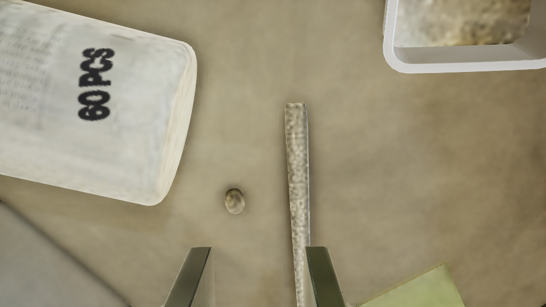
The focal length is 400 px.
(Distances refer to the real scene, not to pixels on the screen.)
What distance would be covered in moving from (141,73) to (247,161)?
6.6 centimetres

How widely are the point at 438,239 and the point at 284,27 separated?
4.36 inches

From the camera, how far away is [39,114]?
0.324 ft

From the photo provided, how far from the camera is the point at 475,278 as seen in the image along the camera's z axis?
0.594ft

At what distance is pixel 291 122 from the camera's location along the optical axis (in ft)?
0.49

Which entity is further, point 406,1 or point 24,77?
point 406,1

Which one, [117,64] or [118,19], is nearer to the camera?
[117,64]

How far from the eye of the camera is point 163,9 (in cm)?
13.9

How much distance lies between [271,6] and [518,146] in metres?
0.11

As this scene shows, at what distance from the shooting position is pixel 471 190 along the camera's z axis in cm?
16.5

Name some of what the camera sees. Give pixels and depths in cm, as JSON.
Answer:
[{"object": "bean", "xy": [237, 198], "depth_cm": 16.0}, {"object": "teaspoon", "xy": [299, 218], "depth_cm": 16.1}]

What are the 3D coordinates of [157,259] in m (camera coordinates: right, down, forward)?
(-0.051, 0.047, 0.175)

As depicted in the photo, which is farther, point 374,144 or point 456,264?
point 456,264

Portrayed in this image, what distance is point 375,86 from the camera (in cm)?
14.9

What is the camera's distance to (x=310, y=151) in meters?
0.16

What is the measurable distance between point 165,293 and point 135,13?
0.394ft

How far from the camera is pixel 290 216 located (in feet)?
0.55

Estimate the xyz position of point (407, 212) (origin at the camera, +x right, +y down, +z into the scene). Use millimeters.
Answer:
(57, 25, 169)
